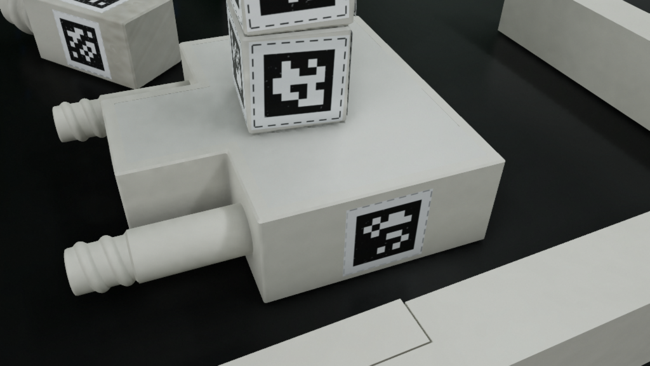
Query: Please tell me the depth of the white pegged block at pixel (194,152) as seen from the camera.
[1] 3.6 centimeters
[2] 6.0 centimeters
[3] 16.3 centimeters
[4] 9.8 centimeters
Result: [3]
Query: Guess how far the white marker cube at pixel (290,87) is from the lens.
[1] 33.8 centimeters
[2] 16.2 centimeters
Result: [2]
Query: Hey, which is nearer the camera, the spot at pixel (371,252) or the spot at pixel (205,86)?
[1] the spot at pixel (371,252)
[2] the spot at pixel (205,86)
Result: [1]
